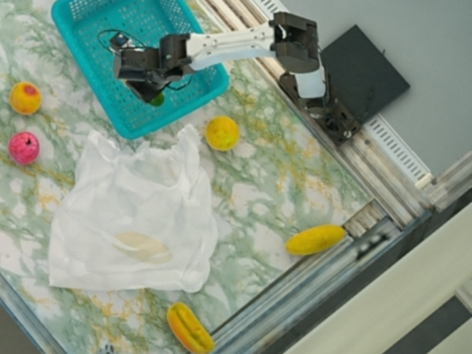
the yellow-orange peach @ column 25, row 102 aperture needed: 7 cm
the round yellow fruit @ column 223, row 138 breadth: 7 cm
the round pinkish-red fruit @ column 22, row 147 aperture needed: 7 cm
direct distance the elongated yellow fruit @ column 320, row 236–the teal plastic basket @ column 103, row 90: 55 cm
